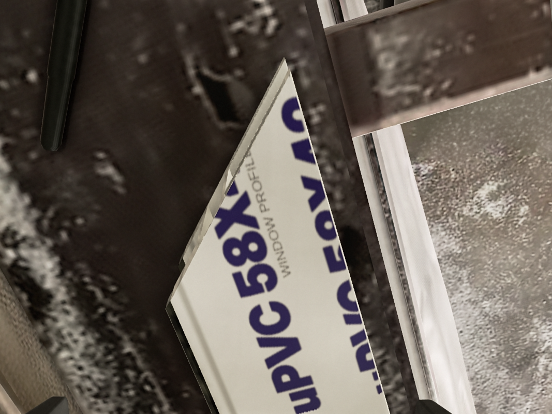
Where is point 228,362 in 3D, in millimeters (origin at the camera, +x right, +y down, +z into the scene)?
(-15, 51, 174)

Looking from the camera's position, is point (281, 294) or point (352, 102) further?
point (352, 102)

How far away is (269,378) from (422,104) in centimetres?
11.5

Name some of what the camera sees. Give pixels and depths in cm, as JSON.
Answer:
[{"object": "black pen", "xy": [65, 28], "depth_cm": 16.6}, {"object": "long white plastic profile", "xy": [243, 263], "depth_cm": 16.1}]

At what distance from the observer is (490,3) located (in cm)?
19.1

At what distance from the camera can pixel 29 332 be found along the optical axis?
21.1cm

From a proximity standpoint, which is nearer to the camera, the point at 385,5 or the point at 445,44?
the point at 445,44

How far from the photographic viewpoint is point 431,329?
678 millimetres

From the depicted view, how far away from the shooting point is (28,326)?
211mm

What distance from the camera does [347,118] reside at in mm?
205

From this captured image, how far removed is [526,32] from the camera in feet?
0.64

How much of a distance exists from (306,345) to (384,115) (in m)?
0.09

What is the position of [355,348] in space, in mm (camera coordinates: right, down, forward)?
(26, 46, 173)

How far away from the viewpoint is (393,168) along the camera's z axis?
2.070 ft

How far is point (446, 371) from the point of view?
725 mm

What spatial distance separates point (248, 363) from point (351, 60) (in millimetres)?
114

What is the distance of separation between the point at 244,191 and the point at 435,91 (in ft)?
0.31

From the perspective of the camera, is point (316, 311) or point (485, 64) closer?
point (316, 311)
